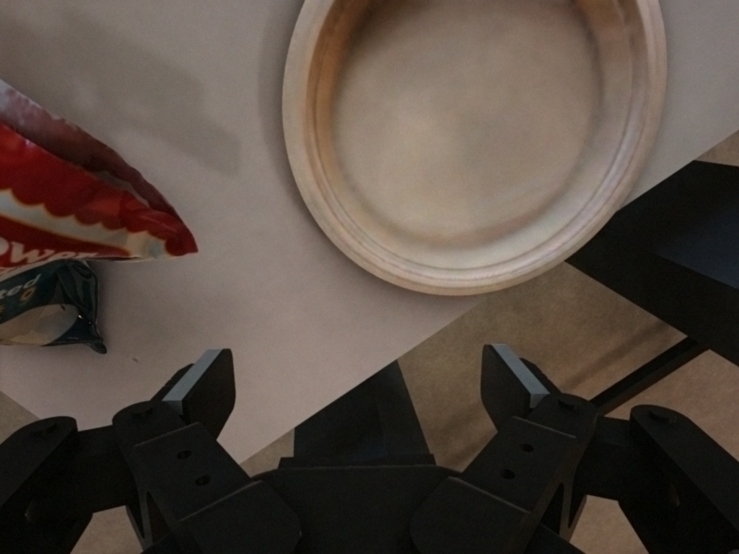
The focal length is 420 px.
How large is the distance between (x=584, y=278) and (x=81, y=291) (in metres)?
1.211

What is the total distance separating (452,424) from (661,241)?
3.273 feet

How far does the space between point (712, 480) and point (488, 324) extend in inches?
45.83

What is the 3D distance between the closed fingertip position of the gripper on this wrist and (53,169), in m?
0.139

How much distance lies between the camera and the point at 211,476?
0.070 meters

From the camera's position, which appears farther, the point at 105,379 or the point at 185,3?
the point at 105,379

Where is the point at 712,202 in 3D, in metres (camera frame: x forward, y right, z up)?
(0.455, 0.368, 0.080)

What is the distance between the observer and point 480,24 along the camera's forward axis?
0.241 m

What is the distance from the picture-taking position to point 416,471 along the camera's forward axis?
80 mm

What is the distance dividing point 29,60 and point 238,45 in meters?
0.107

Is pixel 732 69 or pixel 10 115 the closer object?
pixel 10 115

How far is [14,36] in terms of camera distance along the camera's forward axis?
216 mm

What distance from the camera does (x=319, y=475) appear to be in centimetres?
7.9

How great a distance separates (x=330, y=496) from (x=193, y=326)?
24.2 centimetres

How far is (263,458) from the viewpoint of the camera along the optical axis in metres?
1.270

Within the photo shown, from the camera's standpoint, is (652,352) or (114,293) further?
(652,352)

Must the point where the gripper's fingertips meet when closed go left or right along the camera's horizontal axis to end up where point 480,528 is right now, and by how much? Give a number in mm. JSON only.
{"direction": "right", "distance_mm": 19}

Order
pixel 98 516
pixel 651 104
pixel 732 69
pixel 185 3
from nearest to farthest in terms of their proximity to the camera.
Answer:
pixel 185 3 < pixel 651 104 < pixel 732 69 < pixel 98 516

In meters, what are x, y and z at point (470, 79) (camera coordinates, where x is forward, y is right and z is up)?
(0.250, 0.060, 0.116)

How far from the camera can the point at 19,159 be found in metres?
0.158

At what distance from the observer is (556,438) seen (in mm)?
79

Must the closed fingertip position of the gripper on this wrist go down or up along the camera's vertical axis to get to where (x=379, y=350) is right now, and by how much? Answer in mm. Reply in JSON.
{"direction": "down", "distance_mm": 23}

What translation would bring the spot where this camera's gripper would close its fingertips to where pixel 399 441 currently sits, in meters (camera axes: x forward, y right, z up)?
(0.386, 0.042, -0.177)

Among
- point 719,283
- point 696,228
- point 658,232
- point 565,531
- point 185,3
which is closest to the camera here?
point 565,531

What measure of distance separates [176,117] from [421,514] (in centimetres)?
24.8

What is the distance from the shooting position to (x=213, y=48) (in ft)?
0.754

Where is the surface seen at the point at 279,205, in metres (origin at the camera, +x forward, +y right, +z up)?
(0.266, -0.056, 0.045)
